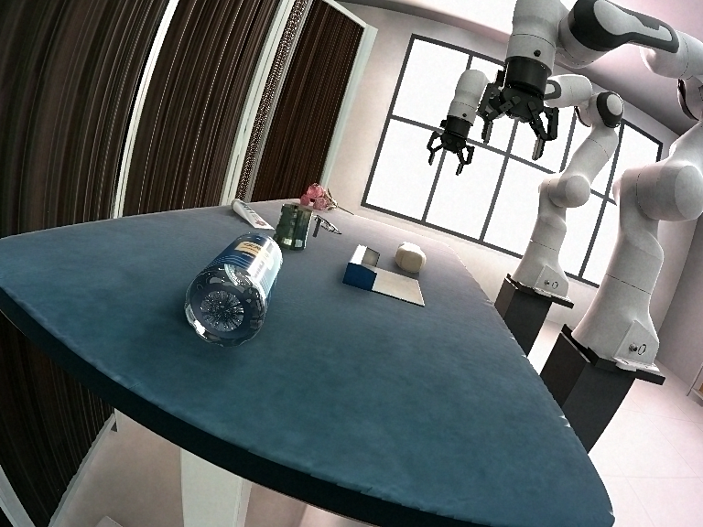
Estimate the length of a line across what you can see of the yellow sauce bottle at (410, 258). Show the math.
Actual span ~ 6.9 cm
Edges: (396, 253), (425, 263)
Span in the image = sqrt((425 - 396)**2 + (263 - 253)**2) = 31 px
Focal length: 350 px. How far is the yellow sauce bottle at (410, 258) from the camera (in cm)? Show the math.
Depth = focal length * actual span / span in the image = 350 * 6.9 / 31 = 77.9 cm
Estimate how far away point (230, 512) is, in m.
0.328
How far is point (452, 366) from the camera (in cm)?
36.7
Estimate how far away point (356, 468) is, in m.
0.190
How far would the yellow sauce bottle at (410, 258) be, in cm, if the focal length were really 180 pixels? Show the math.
Depth = focal length * actual span / span in the image = 180 * 6.9 / 31 = 40.1 cm
